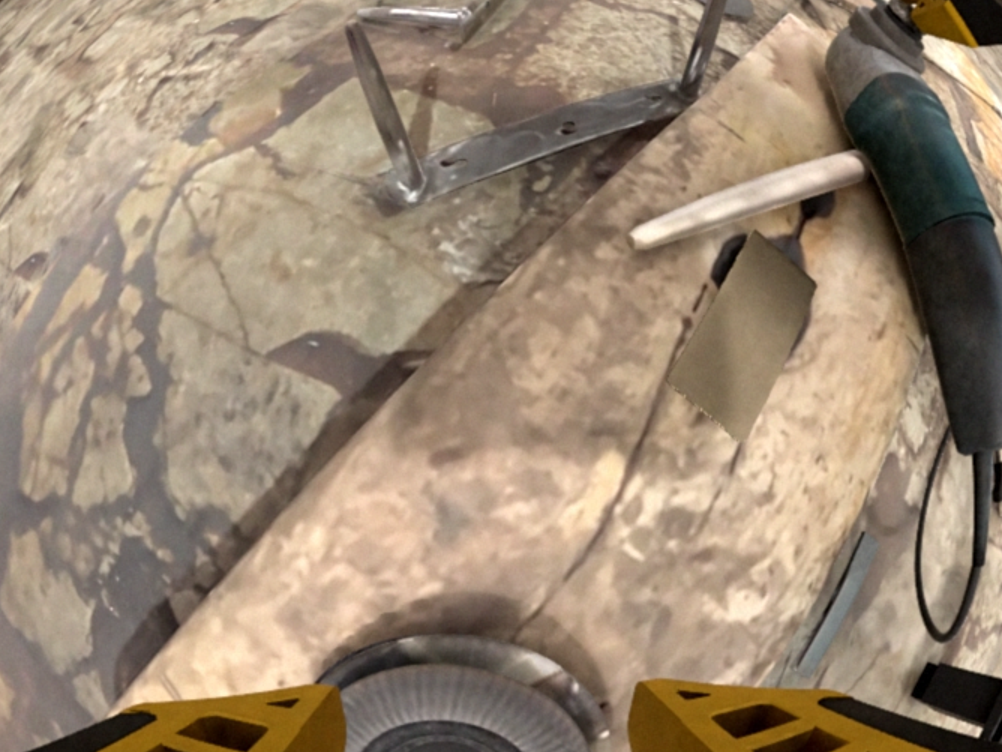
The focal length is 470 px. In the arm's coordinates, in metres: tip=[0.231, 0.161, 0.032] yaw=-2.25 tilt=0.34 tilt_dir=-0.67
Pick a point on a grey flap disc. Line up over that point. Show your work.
Grey flap disc: at (471, 727)
Spot straight below the gripper: (482, 608)
Offset right in the image: about -0.004 m
Offset up in the image: about -0.034 m
Image right, in the arm's axes = (cos(yaw), sin(yaw)) = (cos(-2.25), sin(-2.25)) = (-0.628, -0.778)
Image up, in the arm's axes = (-sin(yaw), cos(yaw)) = (0.778, -0.628)
Move = offset right * image right + offset up * image up = -0.004 * (-0.628, -0.778) + (-0.034) * (0.778, -0.628) = (-0.024, 0.024) m
Target = tip + move = (0.231, 0.161) + (-0.024, 0.024) = (0.207, 0.185) m
Length of the move = sqrt((-0.024)^2 + 0.024^2) = 0.034 m
Lined up before moving (within 0.02 m)? 0.034 >= 0.02, so no
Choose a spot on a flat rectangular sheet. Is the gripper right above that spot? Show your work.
Flat rectangular sheet: at (746, 300)
Spot straight below the gripper: (482, 608)
Offset right in the image: about 0.108 m
Offset up in the image: about 0.110 m
Image right, in the arm's axes = (cos(yaw), sin(yaw)) = (cos(-2.25), sin(-2.25)) = (-0.628, -0.778)
Image up, in the arm's axes = (-sin(yaw), cos(yaw)) = (0.778, -0.628)
Move = offset right * image right + offset up * image up = 0.108 * (-0.628, -0.778) + 0.110 * (0.778, -0.628) = (0.018, -0.153) m
Target = tip + move = (0.231, 0.161) + (0.018, -0.153) = (0.249, 0.008) m
Length of the move = sqrt(0.018^2 + (-0.153)^2) = 0.154 m
Lined up (within 0.02 m)? 0.154 >= 0.02, so no
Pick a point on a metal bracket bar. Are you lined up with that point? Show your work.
Metal bracket bar: at (413, 188)
Spot straight below the gripper: (482, 608)
Offset right in the image: about -0.048 m
Offset up in the image: about 0.259 m
Image right, in the arm's axes = (cos(yaw), sin(yaw)) = (cos(-2.25), sin(-2.25)) = (-0.628, -0.778)
Image up, in the arm's axes = (-sin(yaw), cos(yaw)) = (0.778, -0.628)
Move = offset right * image right + offset up * image up = -0.048 * (-0.628, -0.778) + 0.259 * (0.778, -0.628) = (0.232, -0.125) m
Target = tip + move = (0.231, 0.161) + (0.232, -0.125) = (0.463, 0.036) m
Length of the move = sqrt(0.232^2 + (-0.125)^2) = 0.264 m
Lined up (within 0.02 m)? 0.264 >= 0.02, so no
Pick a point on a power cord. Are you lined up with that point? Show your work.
Power cord: at (932, 626)
Spot straight below the gripper: (482, 608)
Offset right in the image: about 0.290 m
Offset up in the image: about -0.076 m
Image right, in the arm's axes = (cos(yaw), sin(yaw)) = (cos(-2.25), sin(-2.25)) = (-0.628, -0.778)
Image up, in the arm's axes = (-sin(yaw), cos(yaw)) = (0.778, -0.628)
Move = offset right * image right + offset up * image up = 0.290 * (-0.628, -0.778) + (-0.076) * (0.778, -0.628) = (-0.241, -0.178) m
Target = tip + move = (0.231, 0.161) + (-0.241, -0.178) = (-0.010, -0.017) m
Length of the move = sqrt((-0.241)^2 + (-0.178)^2) = 0.300 m
Lined up (within 0.02 m)? 0.300 >= 0.02, so no
